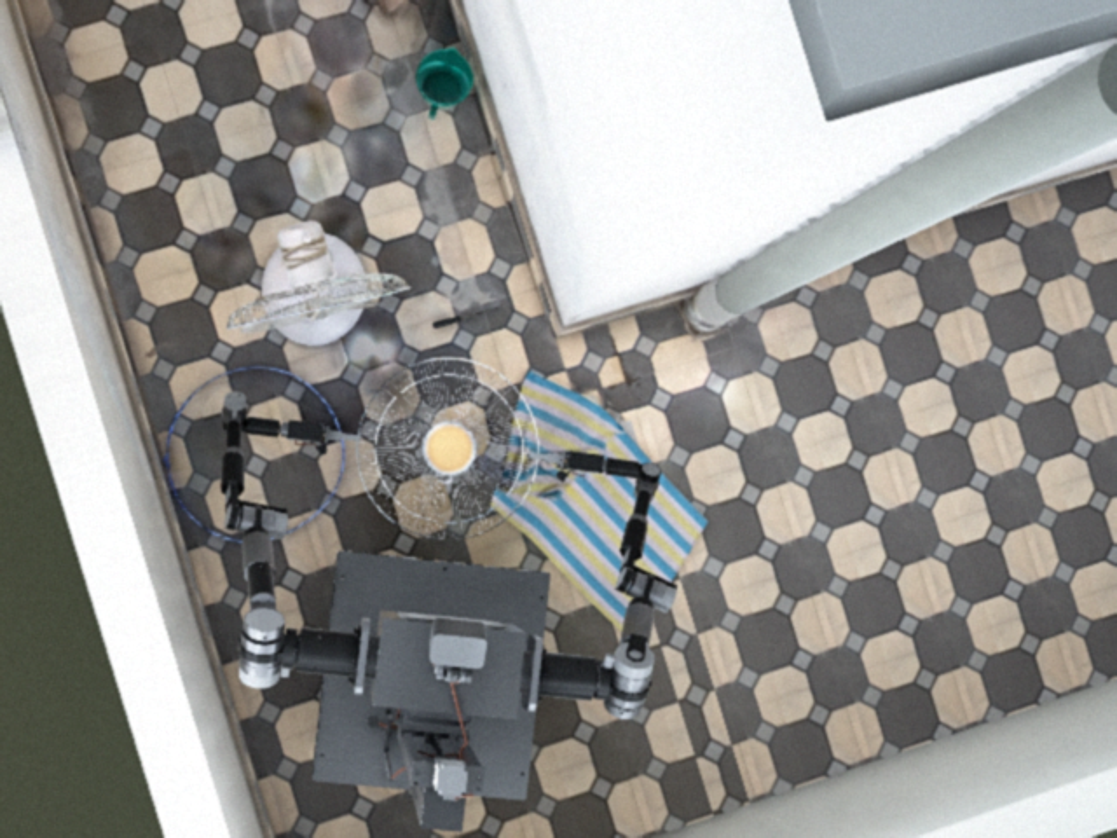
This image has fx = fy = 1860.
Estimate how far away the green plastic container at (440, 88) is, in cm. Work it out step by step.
True size ≈ 15.1 cm
Opposite edges: (435, 50), (454, 106)
Apparent size = √((454 − 435)² + (106 − 50)²) = 59 px
Depth = focal length × true size ÷ apparent size = 1860 × 15.1 ÷ 59 = 476.0 cm
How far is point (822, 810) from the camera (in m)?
4.508
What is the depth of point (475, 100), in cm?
481.6
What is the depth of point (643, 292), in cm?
432.9
